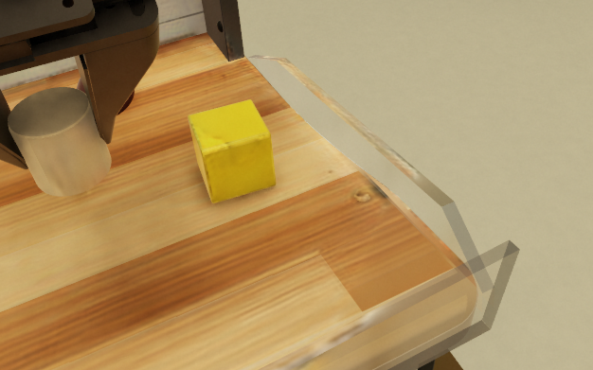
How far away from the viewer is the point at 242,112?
22.8cm

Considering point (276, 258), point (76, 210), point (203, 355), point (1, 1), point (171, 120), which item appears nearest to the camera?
point (1, 1)

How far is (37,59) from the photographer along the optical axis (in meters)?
0.122

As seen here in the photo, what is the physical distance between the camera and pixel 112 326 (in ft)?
0.615

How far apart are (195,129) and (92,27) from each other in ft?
0.312

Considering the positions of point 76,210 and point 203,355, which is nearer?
point 203,355

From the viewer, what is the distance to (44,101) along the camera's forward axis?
18.6 cm

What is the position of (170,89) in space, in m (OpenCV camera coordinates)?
(-0.071, -0.054, 0.298)

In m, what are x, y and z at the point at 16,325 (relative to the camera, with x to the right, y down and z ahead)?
(-0.100, 0.050, 0.189)

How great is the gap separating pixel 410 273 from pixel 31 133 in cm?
14.0

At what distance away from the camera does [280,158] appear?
249mm

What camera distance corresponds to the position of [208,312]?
190 millimetres

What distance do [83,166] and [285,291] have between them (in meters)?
0.085

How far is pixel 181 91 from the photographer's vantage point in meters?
0.296

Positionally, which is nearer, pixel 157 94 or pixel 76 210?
pixel 76 210

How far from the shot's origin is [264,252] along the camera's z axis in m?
0.209

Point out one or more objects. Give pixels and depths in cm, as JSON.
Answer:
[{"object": "cylinder", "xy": [40, 125], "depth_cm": 17.6}, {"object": "yellow block", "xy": [241, 157], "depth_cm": 21.8}]

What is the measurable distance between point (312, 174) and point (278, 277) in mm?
57
